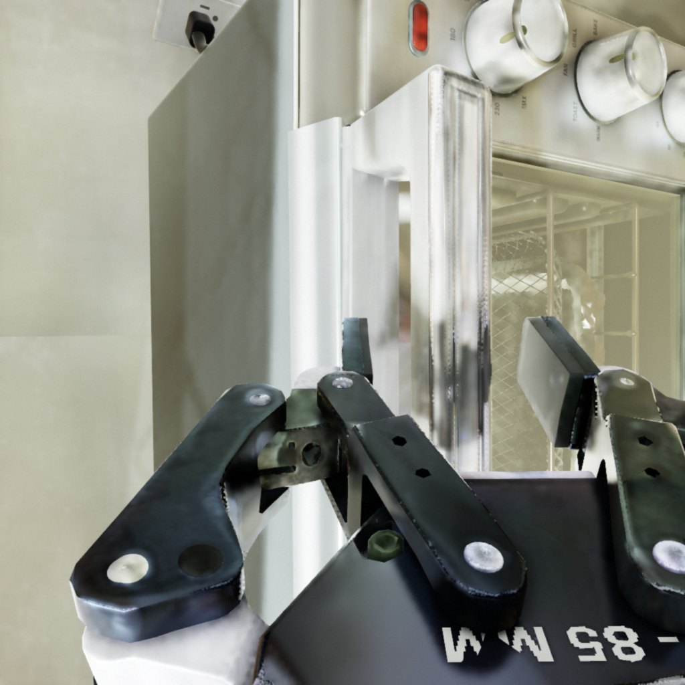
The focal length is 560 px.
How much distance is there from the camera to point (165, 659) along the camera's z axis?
2.87 inches

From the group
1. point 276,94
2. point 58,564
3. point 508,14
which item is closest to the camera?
point 508,14

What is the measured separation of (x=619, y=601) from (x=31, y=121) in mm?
551

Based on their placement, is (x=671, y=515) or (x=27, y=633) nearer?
(x=671, y=515)

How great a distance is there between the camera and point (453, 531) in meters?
0.077

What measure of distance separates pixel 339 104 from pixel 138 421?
555 millimetres

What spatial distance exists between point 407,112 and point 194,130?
0.193 metres

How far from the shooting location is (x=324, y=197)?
0.206 m

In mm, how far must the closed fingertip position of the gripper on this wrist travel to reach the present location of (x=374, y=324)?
38

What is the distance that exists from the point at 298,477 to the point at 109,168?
50.6 centimetres

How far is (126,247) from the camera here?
2.045 ft

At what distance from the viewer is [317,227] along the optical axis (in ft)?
0.685

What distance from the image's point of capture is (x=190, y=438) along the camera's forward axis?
0.104 meters

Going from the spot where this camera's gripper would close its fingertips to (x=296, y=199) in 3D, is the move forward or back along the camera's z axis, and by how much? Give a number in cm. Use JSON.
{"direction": "forward", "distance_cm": 4.3}

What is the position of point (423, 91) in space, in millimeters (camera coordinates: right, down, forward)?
(23, -71, 159)

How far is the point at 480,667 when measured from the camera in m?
0.067

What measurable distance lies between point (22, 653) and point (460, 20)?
576 mm

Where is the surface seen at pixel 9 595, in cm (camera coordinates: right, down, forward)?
(-30.2, 22.9, 50.5)

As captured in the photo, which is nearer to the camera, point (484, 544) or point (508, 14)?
point (484, 544)

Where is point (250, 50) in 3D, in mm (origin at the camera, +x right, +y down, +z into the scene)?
(-42, -135, 257)

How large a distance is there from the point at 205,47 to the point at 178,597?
43.7 centimetres

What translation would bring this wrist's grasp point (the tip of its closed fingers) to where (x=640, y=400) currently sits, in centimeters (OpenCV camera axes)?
(3.2, 1.2, -5.6)

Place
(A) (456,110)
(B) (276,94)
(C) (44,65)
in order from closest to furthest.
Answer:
(A) (456,110) → (B) (276,94) → (C) (44,65)

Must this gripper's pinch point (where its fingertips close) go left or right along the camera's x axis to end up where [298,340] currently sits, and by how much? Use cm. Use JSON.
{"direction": "left", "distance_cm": 4.8}

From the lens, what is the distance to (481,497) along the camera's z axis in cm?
9.4

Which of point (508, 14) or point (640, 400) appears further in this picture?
point (508, 14)

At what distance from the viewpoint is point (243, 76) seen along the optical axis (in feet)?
0.867
